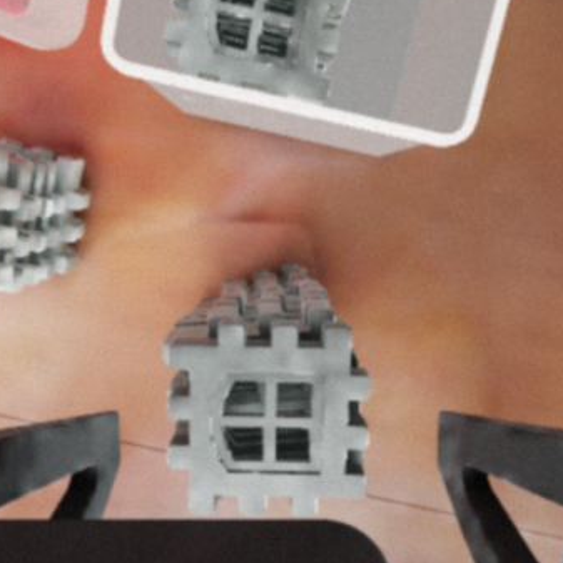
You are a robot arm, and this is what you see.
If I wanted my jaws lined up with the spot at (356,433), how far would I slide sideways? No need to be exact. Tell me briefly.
Approximately 0.02 m to the right.
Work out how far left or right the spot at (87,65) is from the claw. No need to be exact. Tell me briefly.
About 0.08 m to the left.
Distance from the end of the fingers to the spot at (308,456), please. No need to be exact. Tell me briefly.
About 0.02 m straight-line.
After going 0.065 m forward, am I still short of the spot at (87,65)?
yes
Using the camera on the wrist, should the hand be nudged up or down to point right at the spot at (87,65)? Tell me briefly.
Needs to go up.
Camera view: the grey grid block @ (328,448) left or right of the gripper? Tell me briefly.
I'm going with right.
